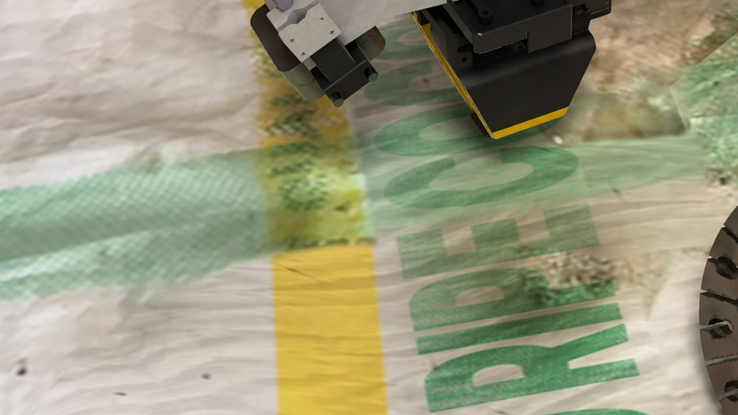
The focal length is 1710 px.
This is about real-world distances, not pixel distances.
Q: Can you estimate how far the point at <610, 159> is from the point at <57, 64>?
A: 268 millimetres
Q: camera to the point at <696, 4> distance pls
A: 809 millimetres
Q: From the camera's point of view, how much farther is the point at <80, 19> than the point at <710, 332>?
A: 188 millimetres
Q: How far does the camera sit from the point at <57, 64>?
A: 818 millimetres
